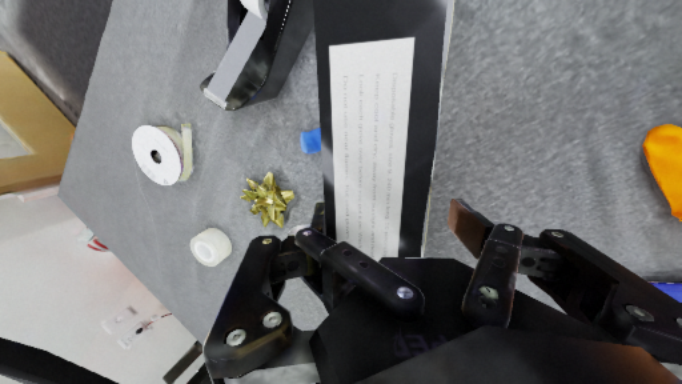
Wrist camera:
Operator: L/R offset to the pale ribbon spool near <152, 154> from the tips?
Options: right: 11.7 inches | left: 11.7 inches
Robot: left: 11.7 inches
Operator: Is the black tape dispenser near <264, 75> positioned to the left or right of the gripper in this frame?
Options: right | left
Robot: left
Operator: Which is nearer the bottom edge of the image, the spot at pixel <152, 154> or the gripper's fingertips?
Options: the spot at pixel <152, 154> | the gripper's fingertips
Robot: the gripper's fingertips
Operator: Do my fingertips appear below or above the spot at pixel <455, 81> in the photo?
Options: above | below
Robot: below
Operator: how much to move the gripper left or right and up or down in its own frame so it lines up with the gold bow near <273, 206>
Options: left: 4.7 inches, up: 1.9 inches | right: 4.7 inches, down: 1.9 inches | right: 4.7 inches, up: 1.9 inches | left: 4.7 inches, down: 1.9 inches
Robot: left: 4.7 inches, down: 1.9 inches
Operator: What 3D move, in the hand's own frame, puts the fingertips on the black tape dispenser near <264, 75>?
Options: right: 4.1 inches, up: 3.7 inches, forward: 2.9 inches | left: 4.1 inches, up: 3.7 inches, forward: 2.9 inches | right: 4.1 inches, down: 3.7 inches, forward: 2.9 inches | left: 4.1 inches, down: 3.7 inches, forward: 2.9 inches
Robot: left: 4.1 inches, up: 3.7 inches, forward: 2.9 inches
